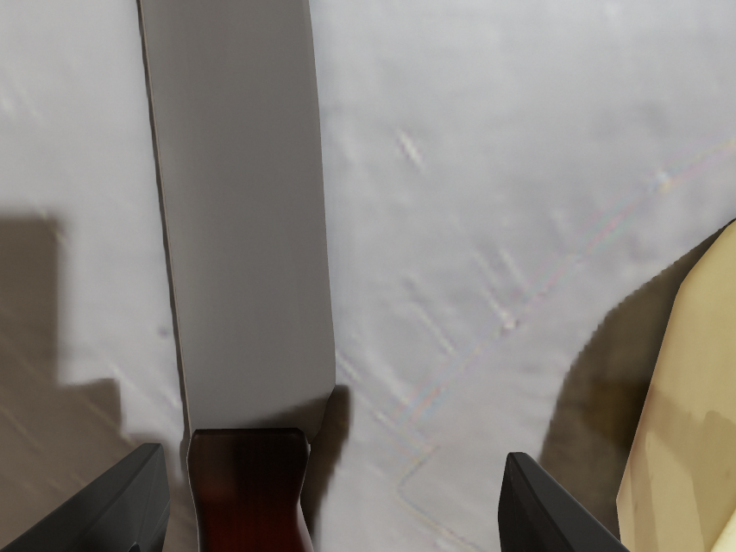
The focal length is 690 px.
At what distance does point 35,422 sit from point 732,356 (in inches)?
6.70

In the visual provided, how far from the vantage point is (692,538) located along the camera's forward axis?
0.465 ft

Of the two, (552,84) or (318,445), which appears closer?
(552,84)

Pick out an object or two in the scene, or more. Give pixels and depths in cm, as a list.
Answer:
- knife [261, 318]: 16.4 cm

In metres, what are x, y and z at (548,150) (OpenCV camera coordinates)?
(0.040, -0.028, 0.152)

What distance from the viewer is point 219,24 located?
0.137 m

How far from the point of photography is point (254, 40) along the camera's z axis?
0.453ft

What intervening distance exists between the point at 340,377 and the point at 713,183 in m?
0.100

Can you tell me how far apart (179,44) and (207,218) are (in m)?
0.037

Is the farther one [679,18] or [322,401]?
[322,401]

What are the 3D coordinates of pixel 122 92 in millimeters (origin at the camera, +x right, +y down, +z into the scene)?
(-52, -39, 147)

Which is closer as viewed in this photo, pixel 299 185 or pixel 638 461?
pixel 299 185

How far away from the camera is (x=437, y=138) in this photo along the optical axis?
15.1 centimetres

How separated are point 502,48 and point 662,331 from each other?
0.082 meters

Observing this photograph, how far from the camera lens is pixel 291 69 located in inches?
5.55

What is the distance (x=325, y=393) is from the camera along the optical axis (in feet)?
0.569

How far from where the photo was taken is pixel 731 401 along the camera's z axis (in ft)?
0.446

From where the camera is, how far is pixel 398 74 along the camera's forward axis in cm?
14.5
